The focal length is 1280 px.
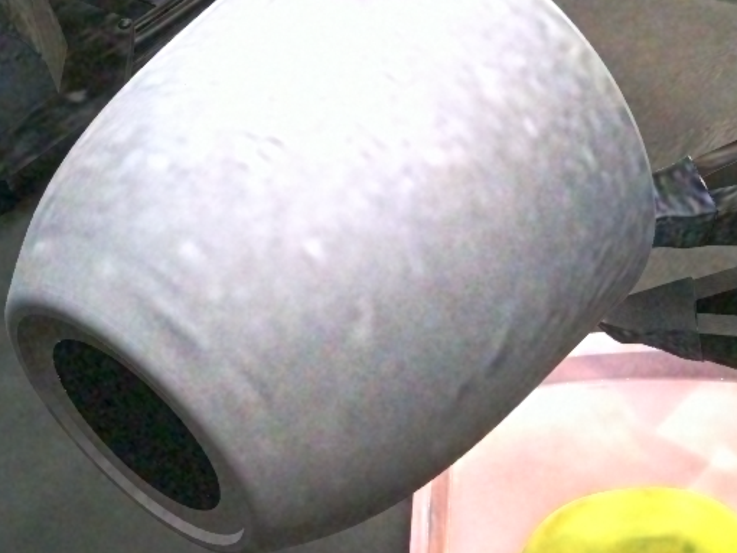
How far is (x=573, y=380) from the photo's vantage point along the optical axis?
537 millimetres

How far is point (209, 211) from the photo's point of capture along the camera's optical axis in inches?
9.44

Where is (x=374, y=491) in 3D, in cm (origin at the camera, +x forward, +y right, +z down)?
(26.0, 0.1, 4.4)

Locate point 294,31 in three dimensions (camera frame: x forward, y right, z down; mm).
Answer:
(261, -15, -50)

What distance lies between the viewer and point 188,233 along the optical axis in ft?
0.785

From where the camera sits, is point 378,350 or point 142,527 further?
point 142,527

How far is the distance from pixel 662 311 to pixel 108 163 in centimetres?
18.7

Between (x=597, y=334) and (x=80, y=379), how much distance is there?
314mm

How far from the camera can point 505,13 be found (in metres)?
0.265

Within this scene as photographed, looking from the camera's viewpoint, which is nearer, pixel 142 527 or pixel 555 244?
pixel 555 244

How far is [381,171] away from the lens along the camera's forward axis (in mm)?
245

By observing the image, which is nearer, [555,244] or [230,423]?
[230,423]

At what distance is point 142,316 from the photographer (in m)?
0.238

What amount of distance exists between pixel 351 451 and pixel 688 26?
21.27 inches

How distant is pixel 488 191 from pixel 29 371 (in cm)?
11.1

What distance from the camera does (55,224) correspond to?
256mm

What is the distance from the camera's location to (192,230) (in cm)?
23.9

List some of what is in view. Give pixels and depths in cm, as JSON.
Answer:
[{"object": "gray tapered container", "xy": [446, 233], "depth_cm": 24.8}, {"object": "toy banana", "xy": [613, 523], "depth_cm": 44.5}]
